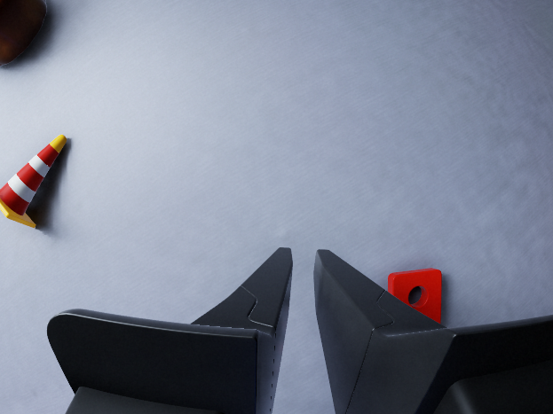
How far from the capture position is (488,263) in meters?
0.144

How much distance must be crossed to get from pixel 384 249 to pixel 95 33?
190 millimetres

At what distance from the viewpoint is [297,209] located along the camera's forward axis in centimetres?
14.4

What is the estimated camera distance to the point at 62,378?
0.138 m

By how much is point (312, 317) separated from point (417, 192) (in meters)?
0.076

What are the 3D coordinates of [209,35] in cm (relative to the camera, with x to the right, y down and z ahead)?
(-3.3, -8.6, 14.7)

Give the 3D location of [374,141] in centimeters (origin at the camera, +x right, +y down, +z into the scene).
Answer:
(4.5, -3.0, 14.6)

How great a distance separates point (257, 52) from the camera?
0.147 metres

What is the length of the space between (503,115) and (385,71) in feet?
0.243

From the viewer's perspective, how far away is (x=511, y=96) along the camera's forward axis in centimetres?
14.9

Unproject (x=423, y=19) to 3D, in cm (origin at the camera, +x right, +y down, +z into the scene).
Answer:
(8.2, -10.5, 15.0)

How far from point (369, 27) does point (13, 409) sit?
12.34 inches

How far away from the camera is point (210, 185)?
0.472 ft

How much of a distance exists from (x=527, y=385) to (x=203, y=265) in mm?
129

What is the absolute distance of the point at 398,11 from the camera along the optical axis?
0.150 m

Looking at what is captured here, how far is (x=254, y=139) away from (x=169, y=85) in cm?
5.1

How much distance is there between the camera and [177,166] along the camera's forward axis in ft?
0.472

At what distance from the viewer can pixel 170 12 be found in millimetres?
147
